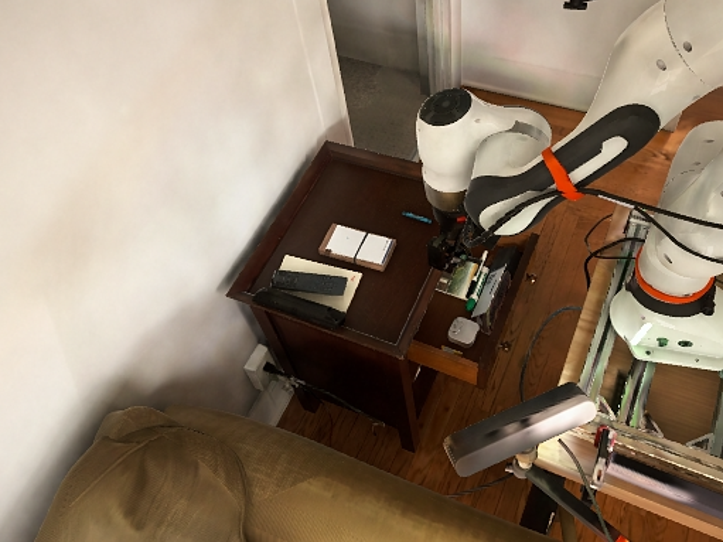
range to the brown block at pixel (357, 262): 1.45 metres
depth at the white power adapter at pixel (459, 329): 1.43 metres
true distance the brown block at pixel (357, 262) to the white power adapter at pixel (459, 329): 0.27 metres
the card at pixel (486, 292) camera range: 1.47 metres
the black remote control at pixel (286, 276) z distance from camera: 1.43 metres
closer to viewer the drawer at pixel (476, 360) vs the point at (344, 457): the point at (344, 457)
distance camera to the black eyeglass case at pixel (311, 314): 1.35 metres
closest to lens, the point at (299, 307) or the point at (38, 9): the point at (38, 9)
